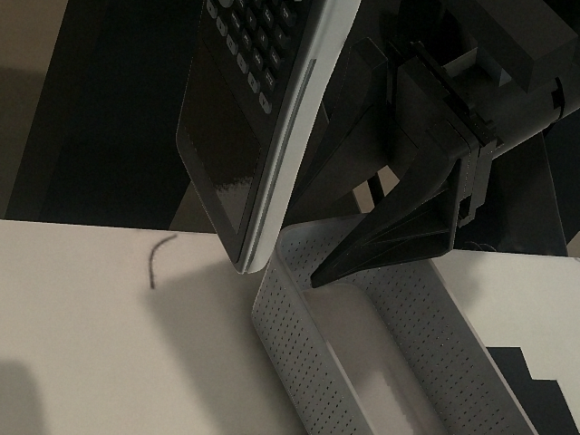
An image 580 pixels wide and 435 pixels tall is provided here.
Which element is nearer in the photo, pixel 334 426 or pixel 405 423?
pixel 334 426

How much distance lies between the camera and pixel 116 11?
3.176 feet

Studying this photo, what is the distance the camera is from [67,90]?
108.6 centimetres

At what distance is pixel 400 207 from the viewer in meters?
0.572

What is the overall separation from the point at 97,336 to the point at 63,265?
48mm

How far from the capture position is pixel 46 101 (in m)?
1.182

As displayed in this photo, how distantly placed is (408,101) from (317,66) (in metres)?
0.190

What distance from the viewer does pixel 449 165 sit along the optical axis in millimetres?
539

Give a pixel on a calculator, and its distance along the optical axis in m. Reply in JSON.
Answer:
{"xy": [256, 48], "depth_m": 0.417}

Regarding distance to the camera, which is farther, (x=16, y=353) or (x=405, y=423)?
(x=405, y=423)

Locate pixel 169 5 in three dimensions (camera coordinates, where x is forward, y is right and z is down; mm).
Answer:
(974, -105, -183)

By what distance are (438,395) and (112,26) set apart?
500 mm

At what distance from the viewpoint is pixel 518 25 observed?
0.511 metres

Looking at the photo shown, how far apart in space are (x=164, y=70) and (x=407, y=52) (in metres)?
0.493

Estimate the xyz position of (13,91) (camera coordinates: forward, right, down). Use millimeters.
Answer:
(1747, -431, -197)

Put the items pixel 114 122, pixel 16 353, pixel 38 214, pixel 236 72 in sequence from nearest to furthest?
1. pixel 236 72
2. pixel 16 353
3. pixel 114 122
4. pixel 38 214

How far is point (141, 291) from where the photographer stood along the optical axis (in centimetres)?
61.9

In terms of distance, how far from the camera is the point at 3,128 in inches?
66.55
